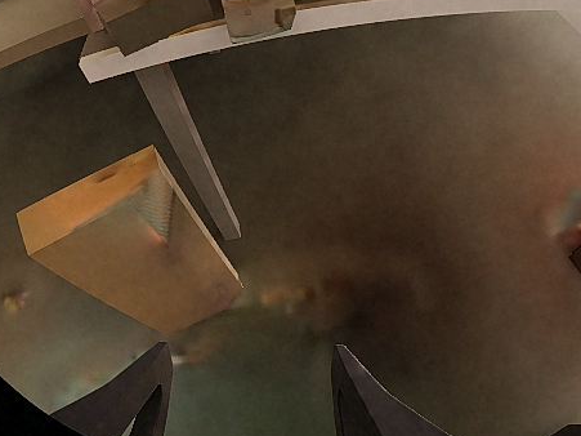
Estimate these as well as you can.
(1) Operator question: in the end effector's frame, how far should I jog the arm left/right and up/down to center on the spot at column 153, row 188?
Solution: Left: 0.143 m; down: 0.076 m
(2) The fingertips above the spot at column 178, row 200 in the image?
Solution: No
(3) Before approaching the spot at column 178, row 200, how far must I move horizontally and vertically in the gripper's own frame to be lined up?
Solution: Left: 0.124 m; down: 0.111 m
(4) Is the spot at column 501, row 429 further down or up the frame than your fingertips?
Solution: Down
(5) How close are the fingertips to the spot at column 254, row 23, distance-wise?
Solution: 0.318 m
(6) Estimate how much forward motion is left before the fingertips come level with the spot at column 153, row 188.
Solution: 0.342 m
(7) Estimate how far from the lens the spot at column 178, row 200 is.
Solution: 0.514 m
